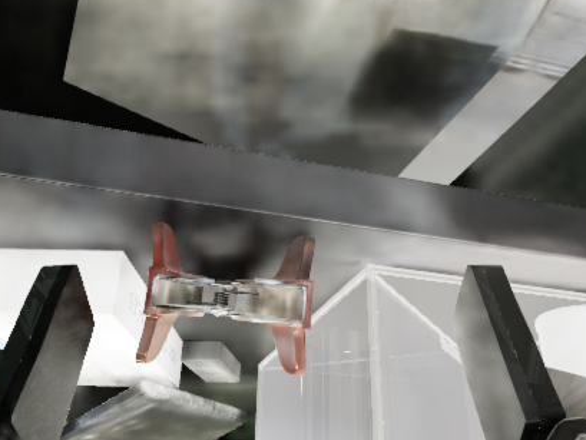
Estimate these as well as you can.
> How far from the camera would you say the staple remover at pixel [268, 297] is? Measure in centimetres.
17.6
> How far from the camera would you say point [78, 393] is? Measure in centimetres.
28.7
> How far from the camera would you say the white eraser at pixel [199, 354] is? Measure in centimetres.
27.2
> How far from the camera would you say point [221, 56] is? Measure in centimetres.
51.8
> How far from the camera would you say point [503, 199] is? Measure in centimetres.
18.3
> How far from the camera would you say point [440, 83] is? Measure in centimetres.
52.9
